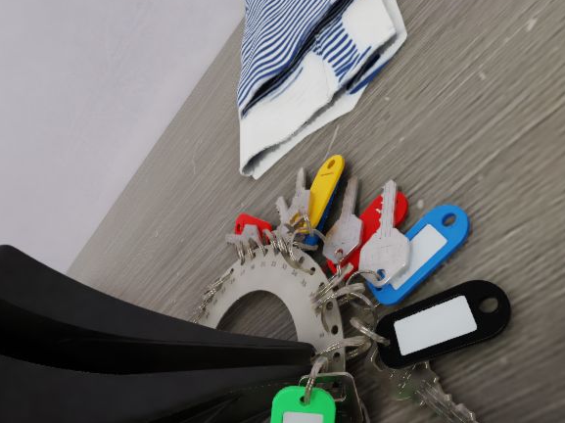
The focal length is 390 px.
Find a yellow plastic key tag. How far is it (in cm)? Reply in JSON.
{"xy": [324, 188], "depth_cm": 21.3}
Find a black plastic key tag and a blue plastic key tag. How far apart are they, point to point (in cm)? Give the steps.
Black plastic key tag: at (449, 321), depth ≈ 13.8 cm
Blue plastic key tag: at (429, 250), depth ≈ 15.7 cm
Gap in the image plane ≈ 2.4 cm
Depth gap = 15.7 - 13.8 = 1.9 cm
Distance = sqrt(gap in the image plane^2 + depth gap^2) = sqrt(2.4^2 + 1.9^2) = 3.1 cm
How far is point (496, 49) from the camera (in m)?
0.173
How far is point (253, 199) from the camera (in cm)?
29.2
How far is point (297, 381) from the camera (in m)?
0.151
